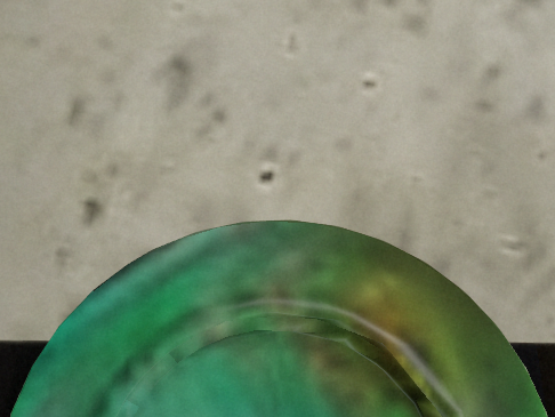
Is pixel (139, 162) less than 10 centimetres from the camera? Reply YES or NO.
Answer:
NO.
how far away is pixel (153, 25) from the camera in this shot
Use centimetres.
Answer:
~24 centimetres.
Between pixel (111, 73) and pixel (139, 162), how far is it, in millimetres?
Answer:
~16 millimetres.
